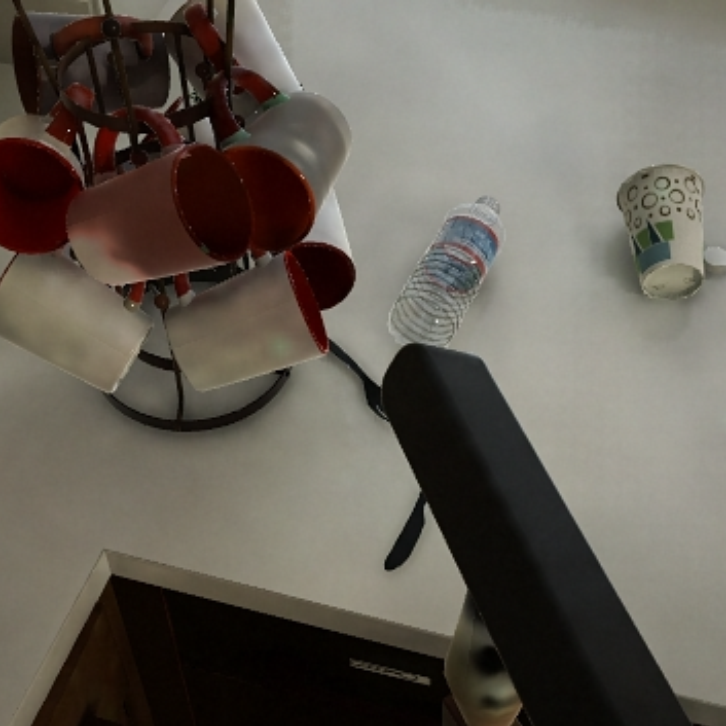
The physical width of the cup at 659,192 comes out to 7.2 centimetres.
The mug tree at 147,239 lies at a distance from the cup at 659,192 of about 56.2 centimetres.
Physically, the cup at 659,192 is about 13.1 centimetres in length.
